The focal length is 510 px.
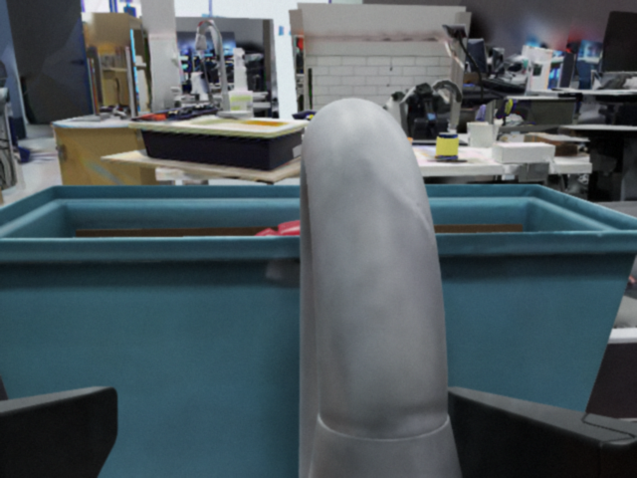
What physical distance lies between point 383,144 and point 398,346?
0.105 feet

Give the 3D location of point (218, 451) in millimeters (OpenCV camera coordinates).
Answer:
(-42, 89, 215)

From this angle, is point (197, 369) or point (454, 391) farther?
point (197, 369)

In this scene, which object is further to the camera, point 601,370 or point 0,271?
point 601,370

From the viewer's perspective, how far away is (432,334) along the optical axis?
0.070m

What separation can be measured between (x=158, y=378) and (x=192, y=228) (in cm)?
8.6

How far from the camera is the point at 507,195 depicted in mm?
285

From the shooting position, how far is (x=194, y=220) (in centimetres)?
26.7

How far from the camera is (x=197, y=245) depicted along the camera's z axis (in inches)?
6.90

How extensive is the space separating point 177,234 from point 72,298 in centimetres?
8.1

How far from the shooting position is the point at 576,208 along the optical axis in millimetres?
247

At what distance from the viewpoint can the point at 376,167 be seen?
0.077m

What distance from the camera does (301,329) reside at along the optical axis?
0.159 m

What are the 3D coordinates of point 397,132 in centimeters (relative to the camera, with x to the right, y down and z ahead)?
(1.3, -1.8, 8.7)

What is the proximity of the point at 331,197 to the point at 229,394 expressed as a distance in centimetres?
15.0

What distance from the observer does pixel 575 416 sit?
6.6 cm

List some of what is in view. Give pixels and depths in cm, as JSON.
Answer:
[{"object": "grey faucet spout", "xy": [351, 356], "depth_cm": 6.8}]

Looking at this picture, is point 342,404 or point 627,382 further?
point 627,382
